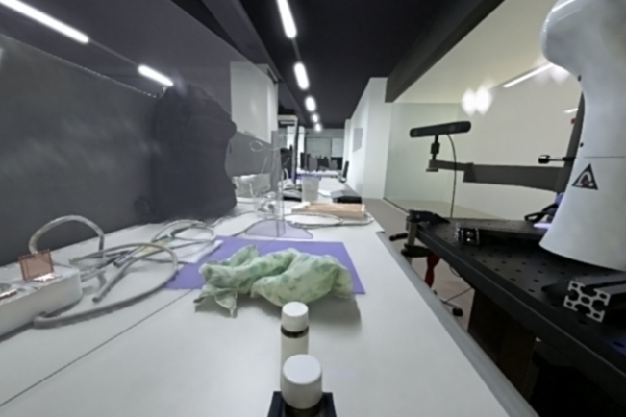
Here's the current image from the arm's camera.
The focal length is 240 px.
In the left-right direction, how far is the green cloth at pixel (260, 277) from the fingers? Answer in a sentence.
The left/right gap between the gripper fingers and the green cloth measures 6.3 centimetres left.
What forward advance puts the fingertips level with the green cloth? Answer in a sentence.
Counting only the direction the gripper points, the green cloth is ahead of the jaw tips by 21.0 centimetres.
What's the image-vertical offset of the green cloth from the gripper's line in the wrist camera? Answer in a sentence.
In the tool frame, the up-or-down offset from the tool line to the green cloth is 4.6 centimetres up.
